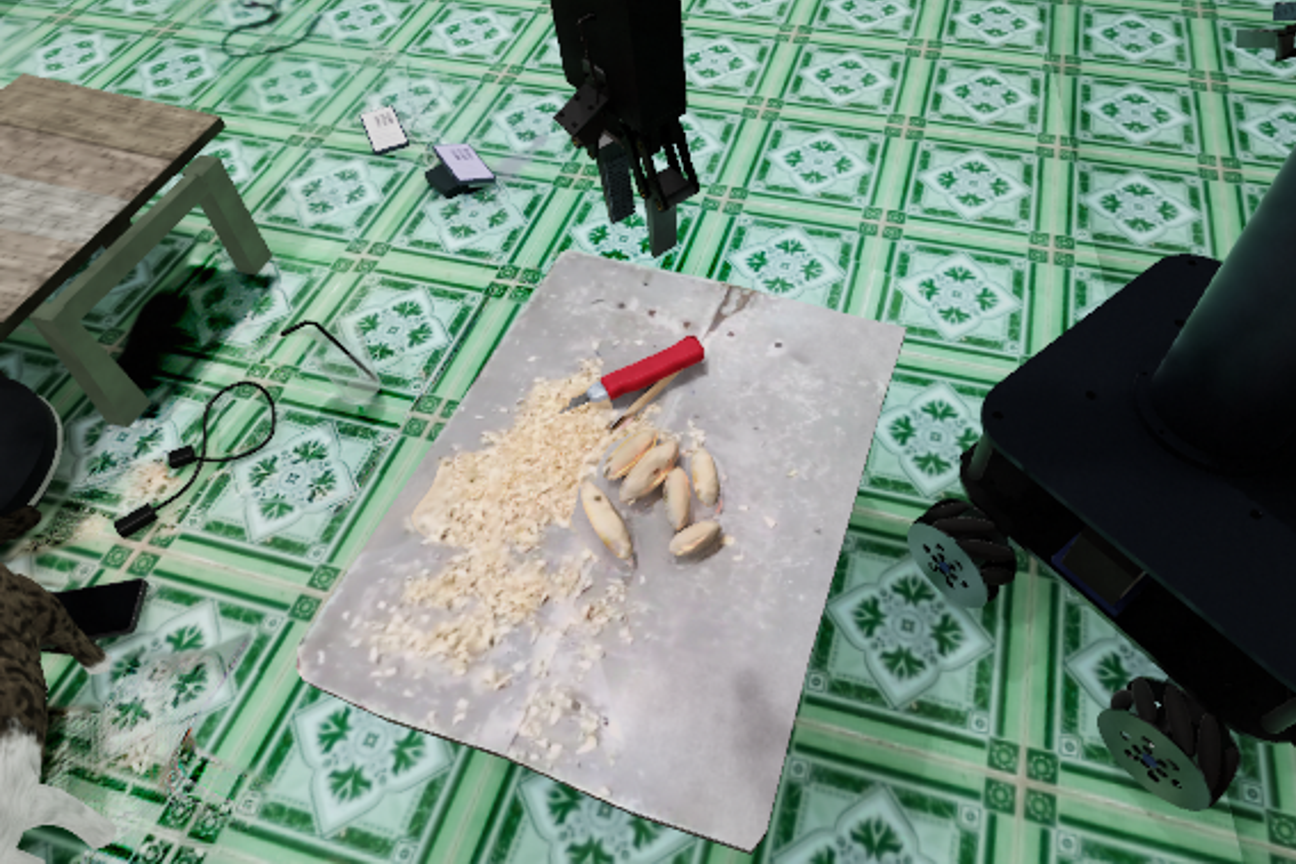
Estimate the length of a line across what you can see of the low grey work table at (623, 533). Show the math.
True size ≈ 49.5 cm
Edges: (411, 474), (829, 591)
Apparent size = √((829 - 411)² + (591 - 474)²) = 434 px
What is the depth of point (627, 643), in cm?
82.6
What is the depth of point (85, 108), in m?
1.428
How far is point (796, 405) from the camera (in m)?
0.998
